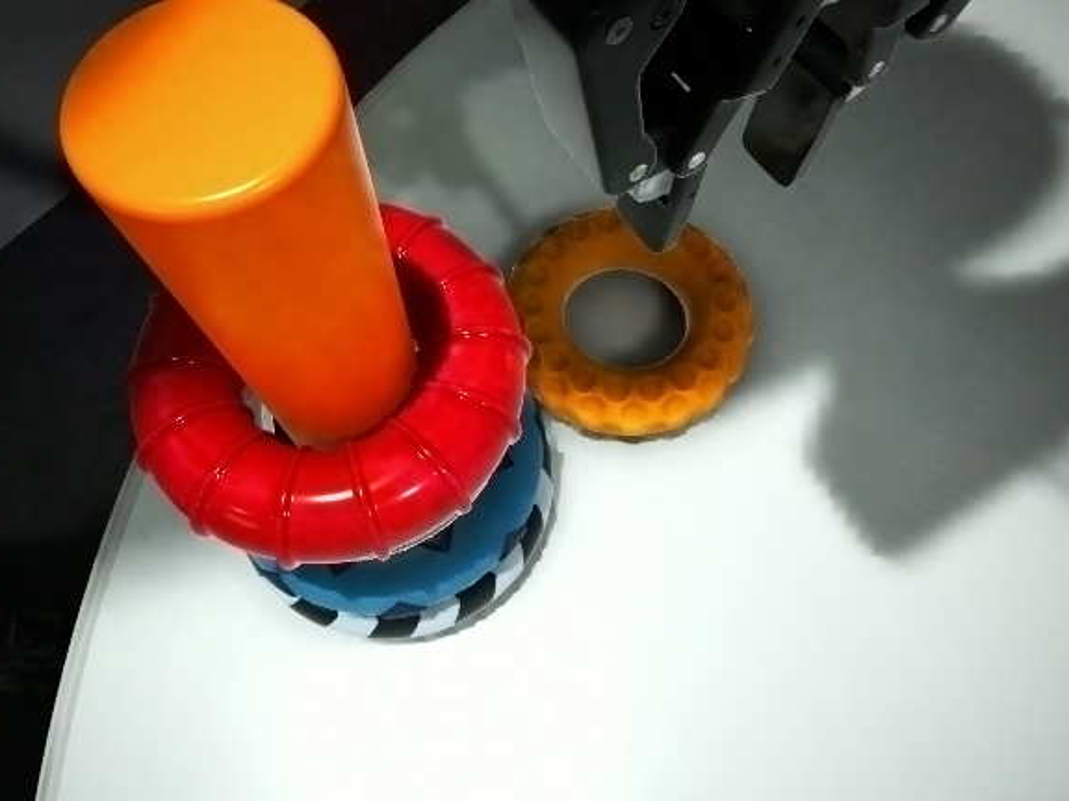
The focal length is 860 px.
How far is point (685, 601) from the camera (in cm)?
27.8
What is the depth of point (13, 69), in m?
1.400
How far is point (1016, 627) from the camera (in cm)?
27.0
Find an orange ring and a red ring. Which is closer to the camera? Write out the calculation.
Orange ring: pixel (661, 410), depth ≈ 28.1 cm
Red ring: pixel (422, 484), depth ≈ 18.1 cm
Compare the depths: 18.1 < 28.1
Closer: red ring
